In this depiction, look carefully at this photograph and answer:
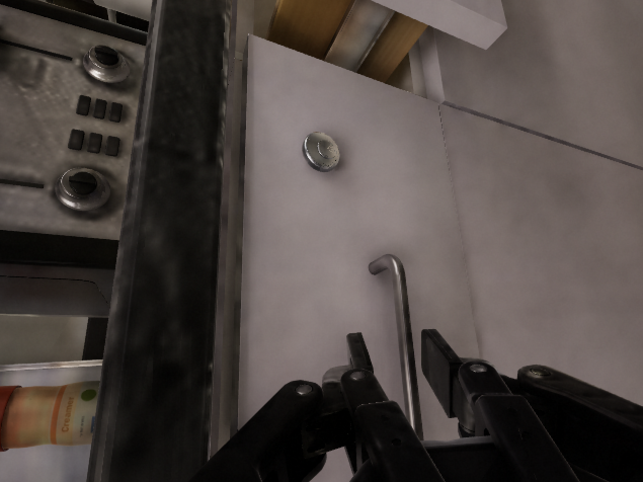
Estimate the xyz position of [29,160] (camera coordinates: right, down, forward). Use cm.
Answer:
(-24.8, -6.8, 32.3)

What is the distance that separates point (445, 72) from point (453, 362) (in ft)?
0.877

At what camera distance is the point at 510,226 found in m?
0.282

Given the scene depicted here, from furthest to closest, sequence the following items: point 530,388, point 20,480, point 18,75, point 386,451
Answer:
point 20,480, point 18,75, point 530,388, point 386,451

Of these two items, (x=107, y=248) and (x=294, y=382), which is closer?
(x=294, y=382)

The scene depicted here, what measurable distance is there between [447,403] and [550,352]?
172 millimetres

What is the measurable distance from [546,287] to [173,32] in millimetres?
304

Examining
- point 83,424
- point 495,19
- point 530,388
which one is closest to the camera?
point 530,388

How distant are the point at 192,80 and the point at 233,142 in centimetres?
4.3

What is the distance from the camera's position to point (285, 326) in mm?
181

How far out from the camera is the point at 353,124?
24.7 cm

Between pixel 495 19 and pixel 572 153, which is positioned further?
pixel 572 153

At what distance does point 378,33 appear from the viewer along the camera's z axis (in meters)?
0.271

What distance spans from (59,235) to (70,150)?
0.272 feet

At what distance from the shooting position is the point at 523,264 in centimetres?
27.3

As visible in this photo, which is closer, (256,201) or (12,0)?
(256,201)

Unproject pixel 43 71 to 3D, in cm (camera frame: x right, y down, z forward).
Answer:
(-25.8, -15.7, 35.6)

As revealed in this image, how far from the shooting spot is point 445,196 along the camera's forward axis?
261 mm

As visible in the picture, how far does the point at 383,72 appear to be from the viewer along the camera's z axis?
312 mm

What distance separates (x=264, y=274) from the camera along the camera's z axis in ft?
0.611

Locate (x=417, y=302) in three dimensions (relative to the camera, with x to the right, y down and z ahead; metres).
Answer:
(0.060, 0.038, 0.219)

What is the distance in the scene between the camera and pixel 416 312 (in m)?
0.216

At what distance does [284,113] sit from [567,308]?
10.24 inches
